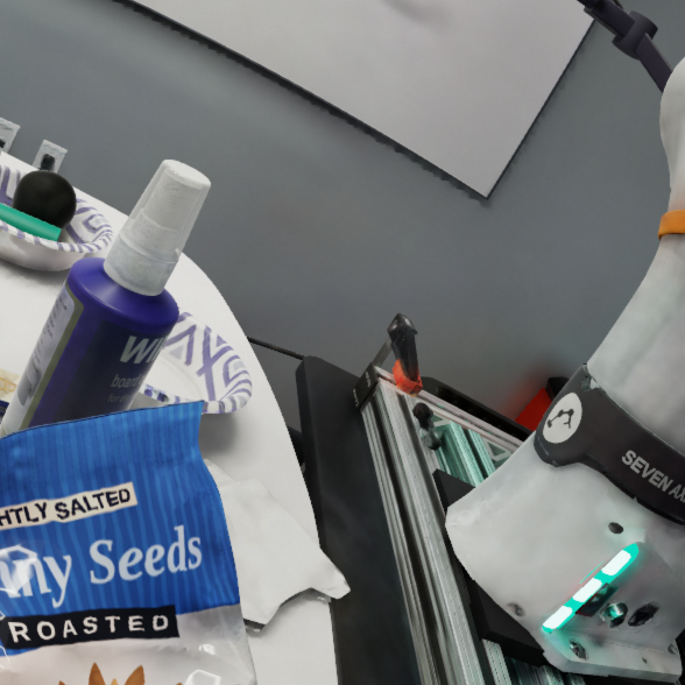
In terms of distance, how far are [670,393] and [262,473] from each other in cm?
27.3

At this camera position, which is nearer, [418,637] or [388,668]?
[388,668]

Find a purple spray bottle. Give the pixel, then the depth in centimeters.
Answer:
(100,348), 29.6 centimeters

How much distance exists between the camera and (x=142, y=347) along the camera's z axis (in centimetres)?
30.4

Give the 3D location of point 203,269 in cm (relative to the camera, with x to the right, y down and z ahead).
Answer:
(-36.1, -19.1, 198.3)

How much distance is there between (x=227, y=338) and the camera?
0.685 metres

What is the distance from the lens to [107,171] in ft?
6.099

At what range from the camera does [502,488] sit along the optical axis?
48.0 centimetres

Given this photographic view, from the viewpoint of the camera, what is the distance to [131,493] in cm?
24.5

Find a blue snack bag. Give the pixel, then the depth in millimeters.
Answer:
(84, 607), 223 millimeters

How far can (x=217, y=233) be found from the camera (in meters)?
1.947

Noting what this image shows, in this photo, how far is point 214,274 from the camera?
6.531 feet

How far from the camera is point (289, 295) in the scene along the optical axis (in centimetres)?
202.8

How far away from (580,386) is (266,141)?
60.35 inches

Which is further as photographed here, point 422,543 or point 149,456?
point 422,543

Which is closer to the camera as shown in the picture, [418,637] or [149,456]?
[149,456]

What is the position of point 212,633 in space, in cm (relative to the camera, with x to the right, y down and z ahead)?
(-4.2, 9.9, 24.6)

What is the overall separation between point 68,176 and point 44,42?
35.4 centimetres

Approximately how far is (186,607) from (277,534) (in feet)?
0.705
